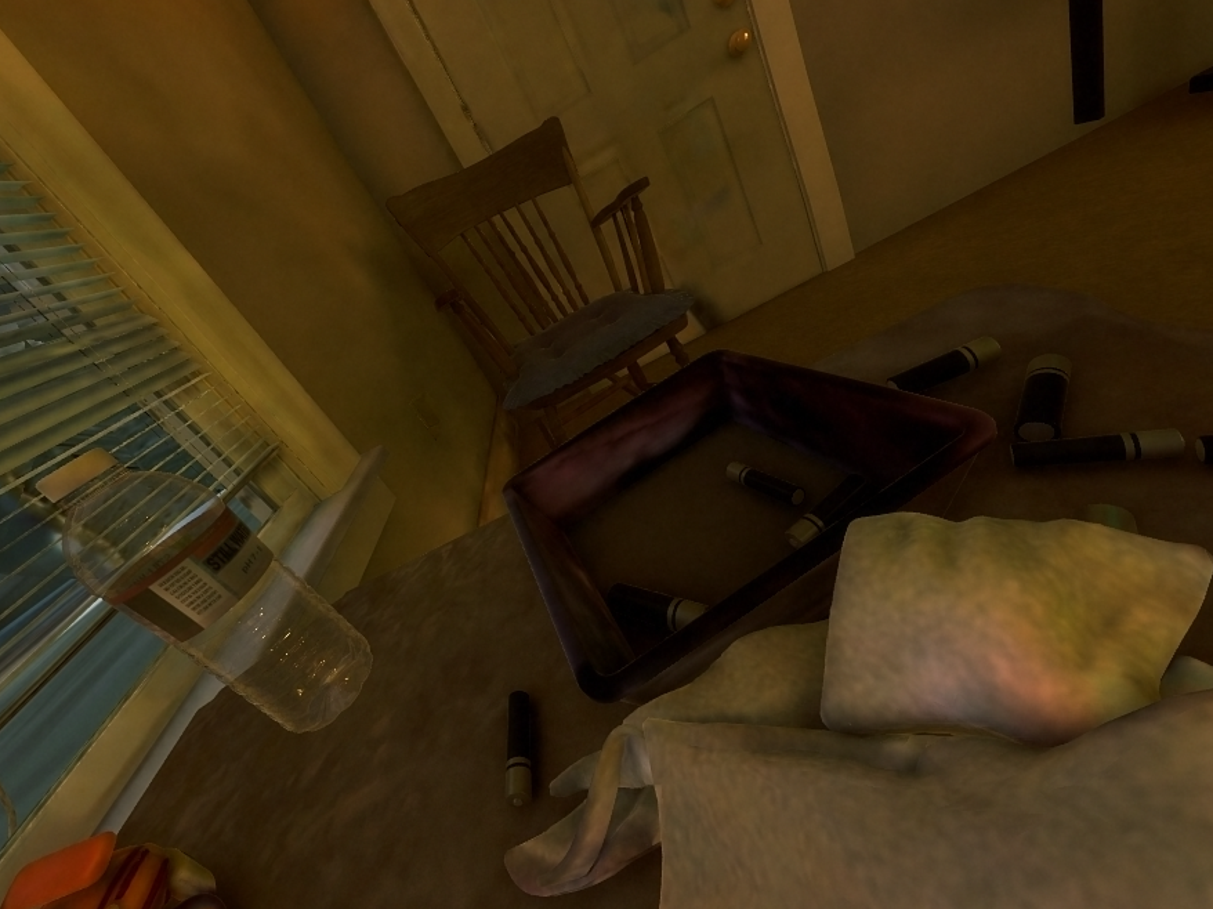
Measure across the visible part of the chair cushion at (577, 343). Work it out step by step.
Actual size ≈ 48.5 cm
Opposite edges: (502, 384), (679, 289)
Apparent size = √((679 − 502)² + (384 − 289)²) = 201 px
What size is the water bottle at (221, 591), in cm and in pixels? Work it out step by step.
Actual size ≈ 17.6 cm
Opposite edges: (77, 491), (361, 688)
Apparent size = √((361 − 77)² + (688 − 491)²) = 346 px
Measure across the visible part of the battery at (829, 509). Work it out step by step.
Actual size ≈ 4.5 cm
Opposite edges: (791, 544), (864, 478)
Apparent size = √((864 − 791)² + (544 − 478)²) = 98 px
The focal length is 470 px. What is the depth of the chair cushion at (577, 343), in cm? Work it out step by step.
Distance from the camera = focal length × actual size ÷ apparent size = 470 × 48.5 ÷ 201 = 113.4 cm
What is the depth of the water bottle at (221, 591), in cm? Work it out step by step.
Distance from the camera = focal length × actual size ÷ apparent size = 470 × 17.6 ÷ 346 = 23.9 cm
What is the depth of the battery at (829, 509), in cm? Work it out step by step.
Distance from the camera = focal length × actual size ÷ apparent size = 470 × 4.5 ÷ 98 = 21.6 cm
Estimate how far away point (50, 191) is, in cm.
56.6
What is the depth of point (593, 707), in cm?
20.5
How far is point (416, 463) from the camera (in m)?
1.095
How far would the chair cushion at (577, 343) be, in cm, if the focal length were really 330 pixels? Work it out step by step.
Distance from the camera = focal length × actual size ÷ apparent size = 330 × 48.5 ÷ 201 = 79.6 cm
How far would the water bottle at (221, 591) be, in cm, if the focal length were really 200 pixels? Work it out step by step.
Distance from the camera = focal length × actual size ÷ apparent size = 200 × 17.6 ÷ 346 = 10.2 cm
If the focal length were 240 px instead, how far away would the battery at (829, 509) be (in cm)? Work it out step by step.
Distance from the camera = focal length × actual size ÷ apparent size = 240 × 4.5 ÷ 98 = 11.0 cm
